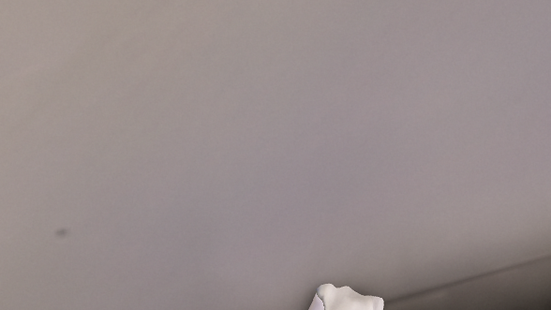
Taking depth into account, the surface at (333,294) and the surface at (318,288) are 1 centimeter apart.
The estimated depth of the surface at (361,305) from the camera is 86 centimeters.
From the viewpoint of this photo, the surface at (318,288) is 85 centimeters away.
